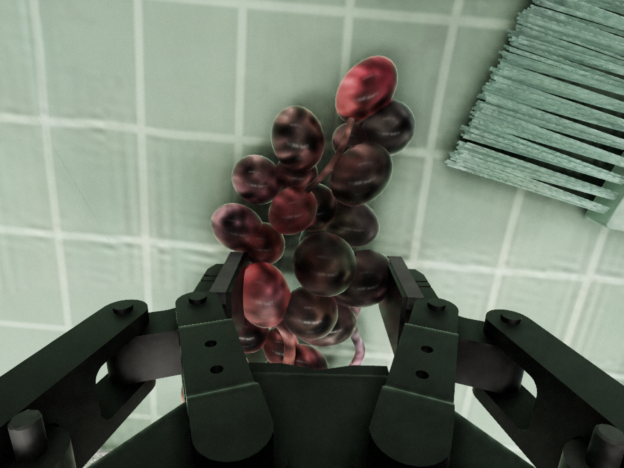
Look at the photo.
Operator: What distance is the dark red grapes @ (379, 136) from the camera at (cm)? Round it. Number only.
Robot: 14
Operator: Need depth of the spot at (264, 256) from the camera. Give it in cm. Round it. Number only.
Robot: 15
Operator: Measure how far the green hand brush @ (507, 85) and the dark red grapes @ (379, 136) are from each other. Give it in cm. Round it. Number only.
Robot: 5
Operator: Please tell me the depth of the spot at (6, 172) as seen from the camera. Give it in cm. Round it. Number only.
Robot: 17
